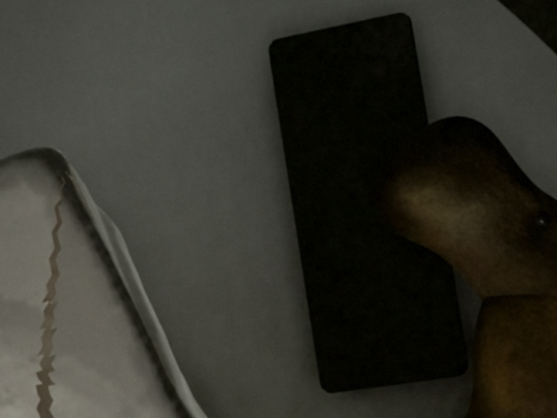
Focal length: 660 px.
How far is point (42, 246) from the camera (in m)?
0.160
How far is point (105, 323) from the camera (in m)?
0.158
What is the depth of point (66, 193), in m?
0.162
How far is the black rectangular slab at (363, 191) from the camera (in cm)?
22.4
